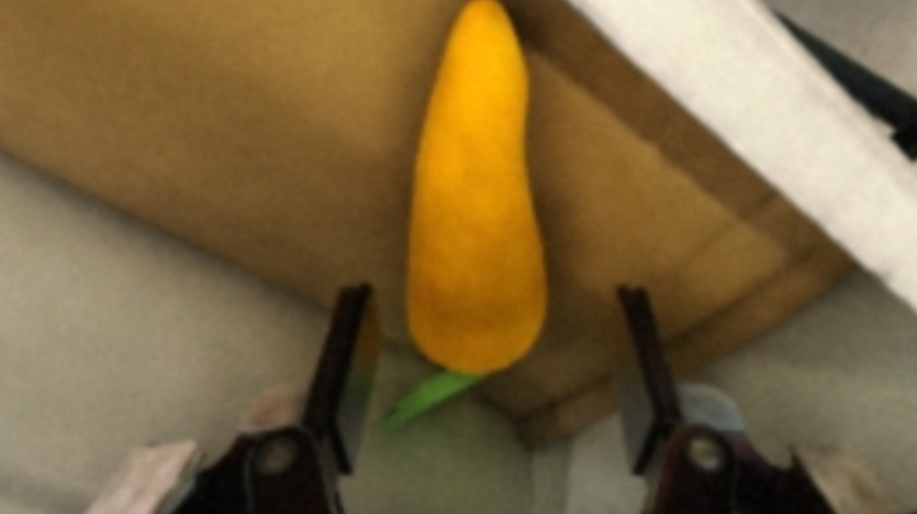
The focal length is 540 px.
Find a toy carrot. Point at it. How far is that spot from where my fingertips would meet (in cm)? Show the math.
Where the fingertips would meet: at (494, 297), depth ≈ 13.9 cm
Toy carrot: at (467, 225), depth ≈ 12.9 cm
Forward = object depth - fingertip depth = 12.9 - 13.9 = -1.0 cm
Right of the fingertips ≈ -0.7 cm
Down from the fingertips ≈ -1.8 cm
Total distance = √(forward² + right² + down²) = √((-1.0)² + (-0.7)² + (-1.8)²) = 2.2 cm
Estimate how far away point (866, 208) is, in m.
0.071
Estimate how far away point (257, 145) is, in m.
0.152
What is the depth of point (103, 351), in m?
0.150
